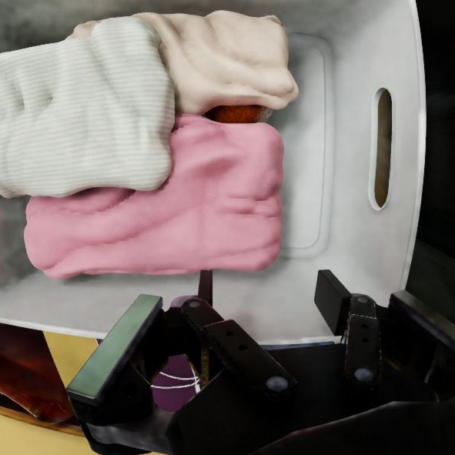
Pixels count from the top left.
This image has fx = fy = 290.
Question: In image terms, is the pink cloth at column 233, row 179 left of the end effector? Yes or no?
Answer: yes

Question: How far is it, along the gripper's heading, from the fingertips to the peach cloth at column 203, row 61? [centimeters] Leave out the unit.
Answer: 8.6

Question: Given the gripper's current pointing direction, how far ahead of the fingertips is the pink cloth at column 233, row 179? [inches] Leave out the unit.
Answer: 3.2

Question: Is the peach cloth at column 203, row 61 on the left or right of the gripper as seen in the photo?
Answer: left

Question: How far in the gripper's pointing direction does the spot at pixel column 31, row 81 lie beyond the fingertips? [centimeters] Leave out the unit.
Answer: 5.8

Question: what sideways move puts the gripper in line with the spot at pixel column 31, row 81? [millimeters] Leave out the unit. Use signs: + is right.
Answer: -182

